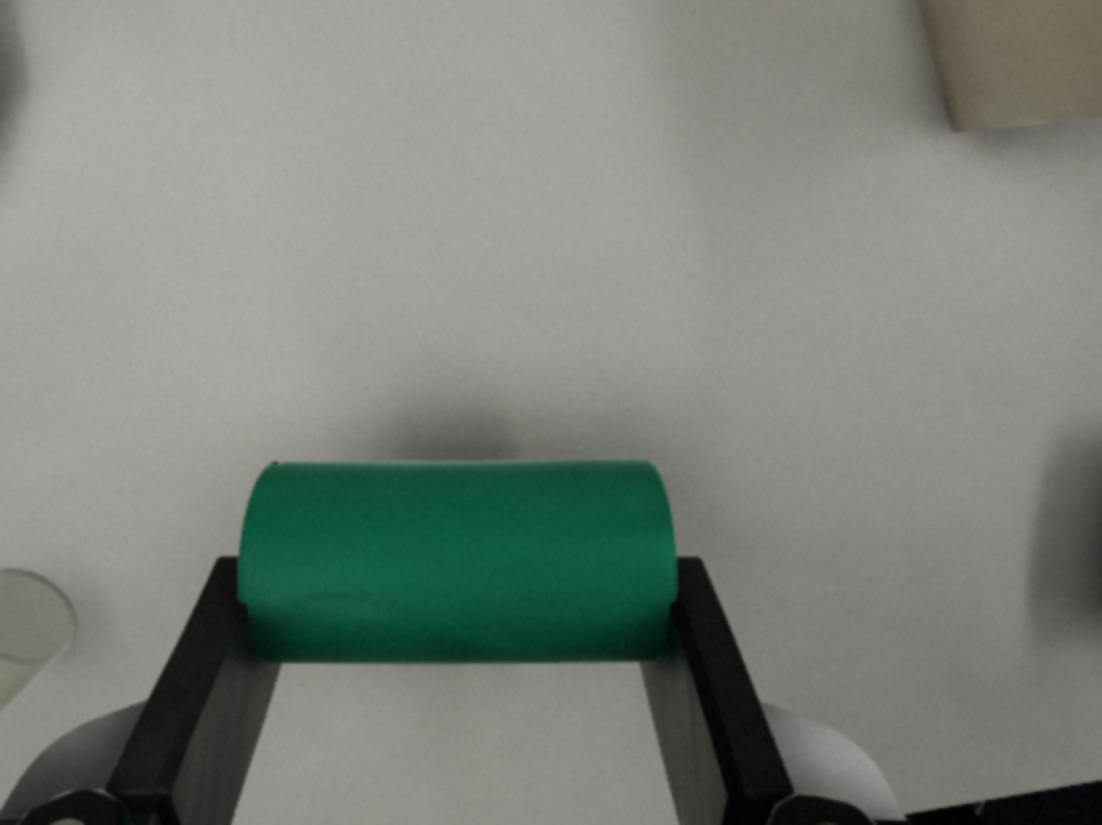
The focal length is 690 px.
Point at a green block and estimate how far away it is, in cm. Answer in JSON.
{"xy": [399, 525], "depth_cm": 9.5}
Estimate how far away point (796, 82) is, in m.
0.124
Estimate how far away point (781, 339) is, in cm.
13.8
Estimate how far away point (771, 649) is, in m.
0.160
